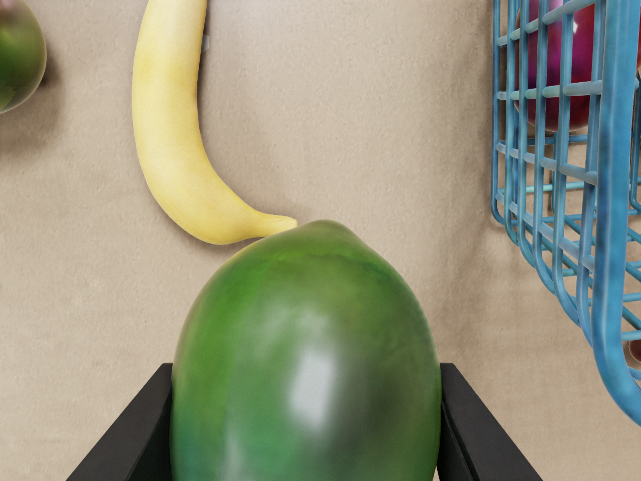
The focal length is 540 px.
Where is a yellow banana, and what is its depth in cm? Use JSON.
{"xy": [176, 169], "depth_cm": 27.1}
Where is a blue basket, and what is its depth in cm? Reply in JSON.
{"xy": [615, 23], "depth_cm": 15.1}
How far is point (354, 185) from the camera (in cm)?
32.8
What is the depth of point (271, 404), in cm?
9.1
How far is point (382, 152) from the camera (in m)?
0.33
